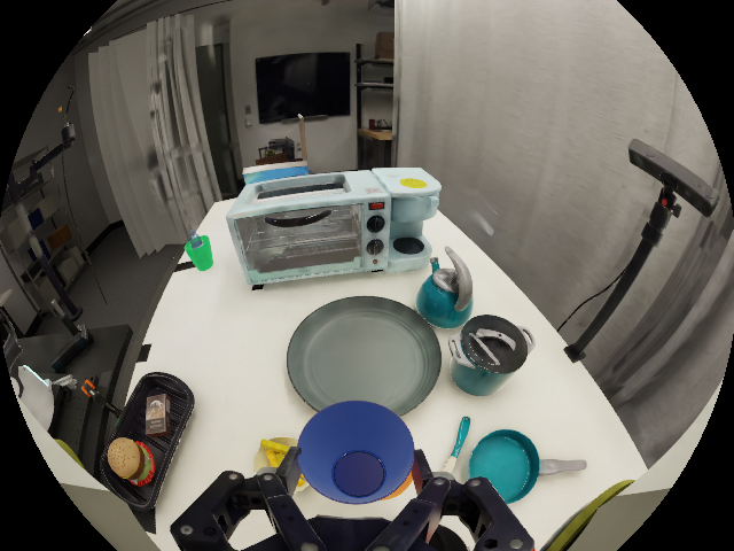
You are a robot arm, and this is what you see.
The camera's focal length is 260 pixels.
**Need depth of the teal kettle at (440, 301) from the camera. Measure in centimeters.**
45.1 cm

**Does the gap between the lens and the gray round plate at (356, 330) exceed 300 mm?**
Yes

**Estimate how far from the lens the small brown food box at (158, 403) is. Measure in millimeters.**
298 mm

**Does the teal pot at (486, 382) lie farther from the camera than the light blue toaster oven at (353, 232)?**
No

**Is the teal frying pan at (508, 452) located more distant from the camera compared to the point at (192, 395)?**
No

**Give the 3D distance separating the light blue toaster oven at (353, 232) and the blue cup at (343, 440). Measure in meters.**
0.386 m

